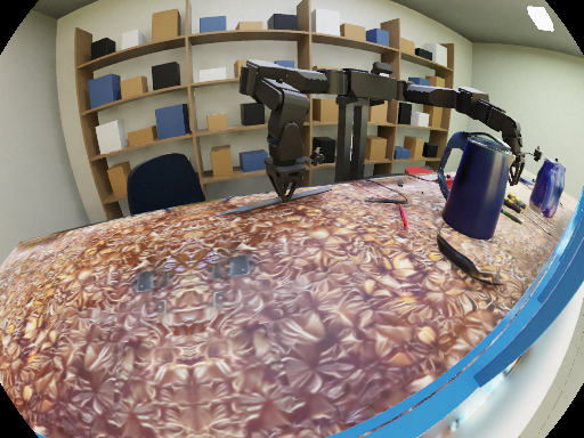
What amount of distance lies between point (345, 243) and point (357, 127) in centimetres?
85.3

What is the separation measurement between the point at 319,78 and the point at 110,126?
6.234 feet

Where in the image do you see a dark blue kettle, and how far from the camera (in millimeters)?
[483,189], 386 millimeters

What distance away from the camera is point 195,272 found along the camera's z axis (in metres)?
0.375

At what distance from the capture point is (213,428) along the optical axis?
0.160 metres

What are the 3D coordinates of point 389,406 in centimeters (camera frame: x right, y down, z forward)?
(10.6, 20.4, 17.7)

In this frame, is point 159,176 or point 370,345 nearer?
point 370,345

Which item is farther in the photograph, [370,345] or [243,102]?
[243,102]

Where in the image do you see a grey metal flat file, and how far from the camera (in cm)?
(240, 210), 53.1 cm

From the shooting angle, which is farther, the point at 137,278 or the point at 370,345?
the point at 137,278

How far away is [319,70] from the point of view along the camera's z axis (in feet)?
2.475

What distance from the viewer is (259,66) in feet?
1.574

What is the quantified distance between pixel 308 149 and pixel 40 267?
7.086 feet

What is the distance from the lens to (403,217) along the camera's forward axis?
507 millimetres

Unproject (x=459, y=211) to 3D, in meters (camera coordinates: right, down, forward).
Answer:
(0.398, -0.018, 0.449)

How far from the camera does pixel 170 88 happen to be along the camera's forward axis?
1.483m

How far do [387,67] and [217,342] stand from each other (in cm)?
103.8

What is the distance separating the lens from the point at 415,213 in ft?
1.778

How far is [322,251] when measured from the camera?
0.424 meters
